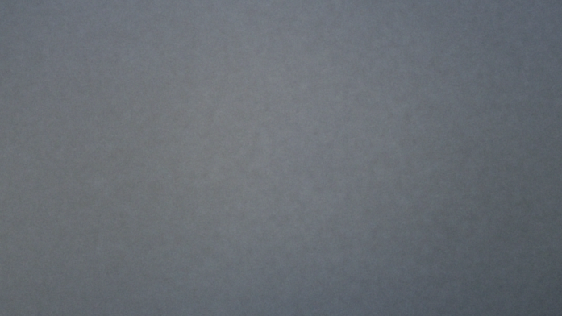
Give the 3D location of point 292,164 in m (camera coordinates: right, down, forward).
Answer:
(0.003, 0.002, 0.269)

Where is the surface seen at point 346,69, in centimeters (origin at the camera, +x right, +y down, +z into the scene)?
(1.9, -2.5, 27.2)

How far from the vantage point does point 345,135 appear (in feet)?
0.884

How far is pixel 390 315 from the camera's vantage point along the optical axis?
26.2 cm

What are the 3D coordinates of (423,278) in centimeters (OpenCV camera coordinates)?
(3.9, 3.3, 26.3)

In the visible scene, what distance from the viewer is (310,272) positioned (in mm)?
264

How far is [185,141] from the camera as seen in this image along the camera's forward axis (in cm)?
27.1

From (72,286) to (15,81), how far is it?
6.1cm

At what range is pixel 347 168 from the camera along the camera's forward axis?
0.268 m

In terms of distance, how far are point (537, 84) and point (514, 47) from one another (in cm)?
1.2

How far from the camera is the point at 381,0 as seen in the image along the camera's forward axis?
27.5 centimetres

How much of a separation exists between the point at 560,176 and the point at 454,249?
37 mm

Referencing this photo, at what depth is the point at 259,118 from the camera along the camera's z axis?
271mm

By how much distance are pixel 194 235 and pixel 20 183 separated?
0.051m

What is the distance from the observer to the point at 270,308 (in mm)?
263

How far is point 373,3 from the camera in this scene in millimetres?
275

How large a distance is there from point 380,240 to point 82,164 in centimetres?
8.6

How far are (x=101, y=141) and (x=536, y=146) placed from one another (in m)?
0.123
